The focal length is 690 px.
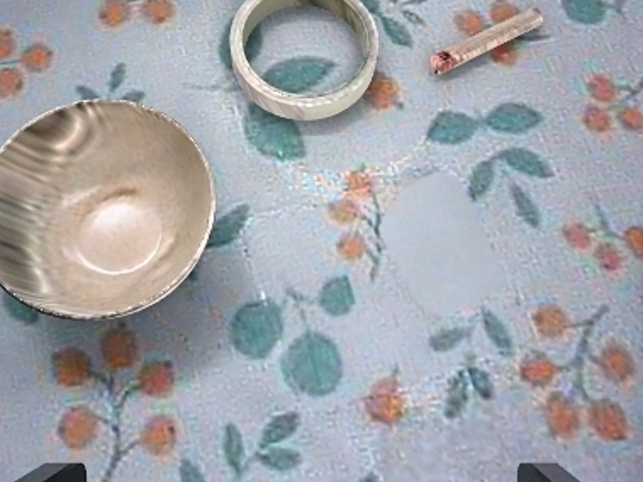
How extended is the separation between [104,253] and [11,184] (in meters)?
0.061

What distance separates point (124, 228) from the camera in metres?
0.397

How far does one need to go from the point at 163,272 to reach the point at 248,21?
16.7cm

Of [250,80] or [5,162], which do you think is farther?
[250,80]

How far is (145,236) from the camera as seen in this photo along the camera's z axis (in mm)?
396

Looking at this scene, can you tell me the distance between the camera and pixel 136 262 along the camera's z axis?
39.2 centimetres

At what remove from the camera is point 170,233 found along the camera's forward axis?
396mm

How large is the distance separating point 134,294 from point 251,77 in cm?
14.5

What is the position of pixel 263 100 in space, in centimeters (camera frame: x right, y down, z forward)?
(-3.5, -8.6, 41.8)

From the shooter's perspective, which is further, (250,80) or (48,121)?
(250,80)

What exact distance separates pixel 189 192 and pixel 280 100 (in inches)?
3.07

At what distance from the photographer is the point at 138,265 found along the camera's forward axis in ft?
1.285

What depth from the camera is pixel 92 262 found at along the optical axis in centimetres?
39.1

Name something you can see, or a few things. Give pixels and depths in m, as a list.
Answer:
- light wooden stick [467, 48]: 0.435 m
- beige bowl [131, 194]: 0.403 m

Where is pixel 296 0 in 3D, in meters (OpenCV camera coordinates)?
(-0.017, -0.158, 0.447)

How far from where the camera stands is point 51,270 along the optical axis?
380mm

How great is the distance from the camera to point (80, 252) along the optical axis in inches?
15.44
